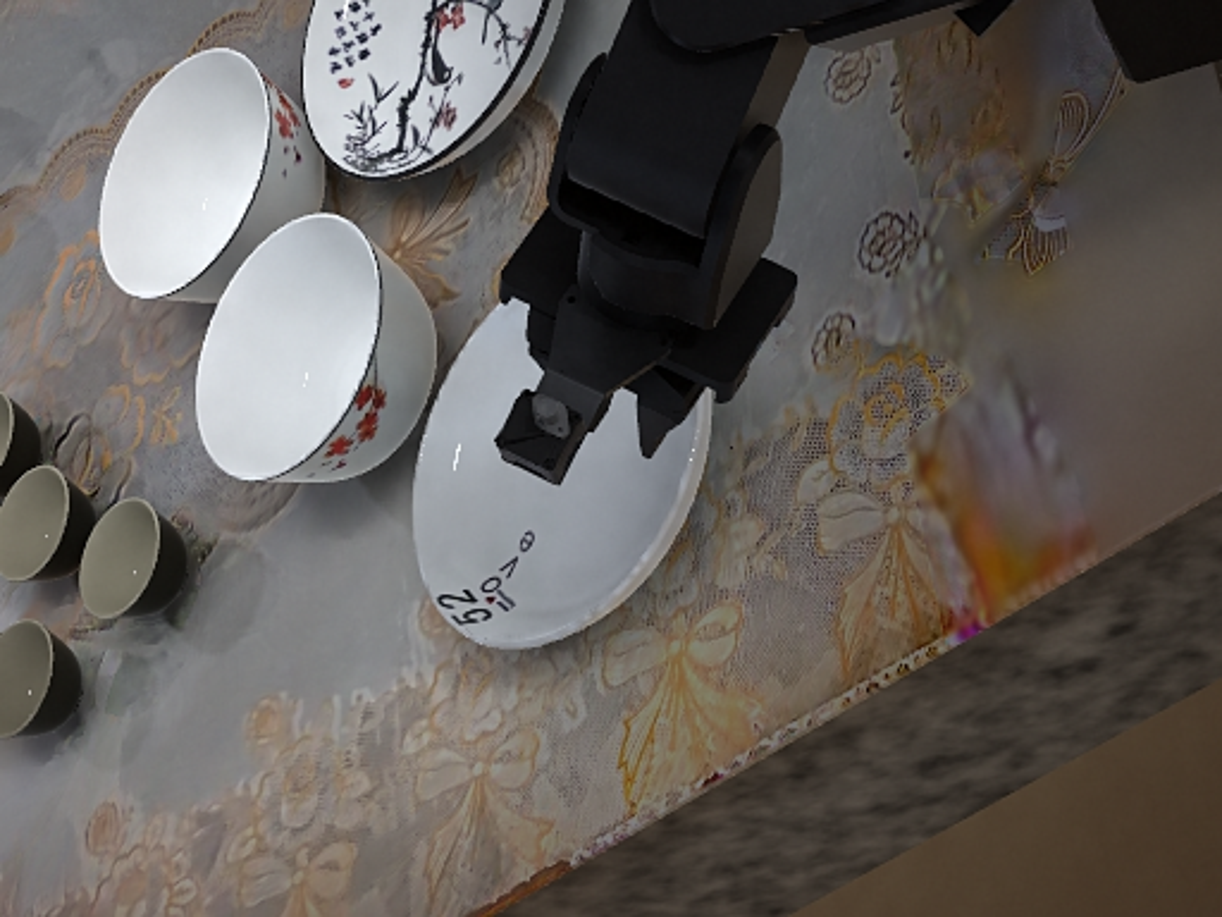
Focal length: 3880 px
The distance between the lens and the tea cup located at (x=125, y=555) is one hundred ninety-three centimetres.
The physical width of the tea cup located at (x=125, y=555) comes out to six centimetres.
